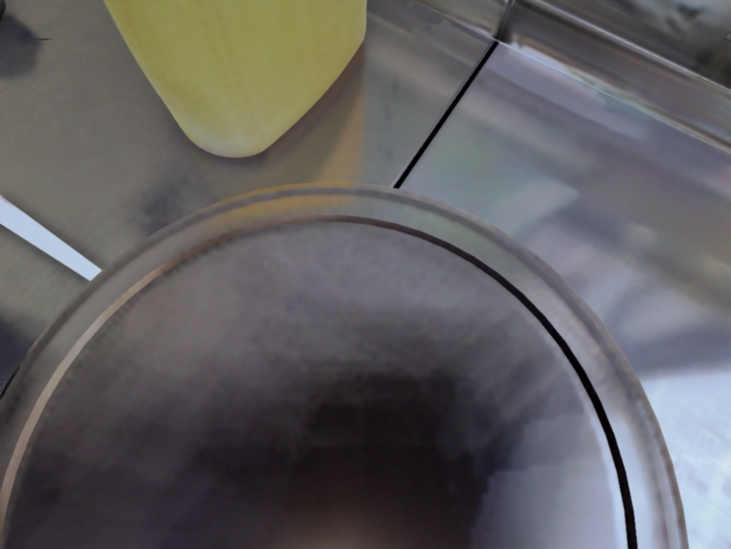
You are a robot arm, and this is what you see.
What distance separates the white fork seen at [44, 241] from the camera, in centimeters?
The camera is 23.8 cm from the white fork seen at [44, 241].
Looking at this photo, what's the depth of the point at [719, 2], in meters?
Looks like 0.225 m.
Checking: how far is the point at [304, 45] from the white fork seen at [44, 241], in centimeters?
Best guess: 17.9 cm.
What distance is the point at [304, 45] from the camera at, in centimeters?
It's about 23.1 cm away.
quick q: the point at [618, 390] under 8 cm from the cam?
yep
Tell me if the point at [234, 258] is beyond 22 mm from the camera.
yep
